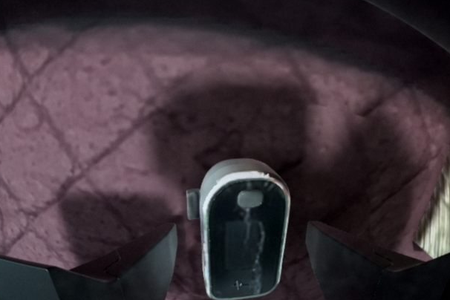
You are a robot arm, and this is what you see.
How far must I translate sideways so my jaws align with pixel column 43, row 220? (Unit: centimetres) Left 10.6 centimetres.
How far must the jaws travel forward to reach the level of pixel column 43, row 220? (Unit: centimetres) 1.1 centimetres.
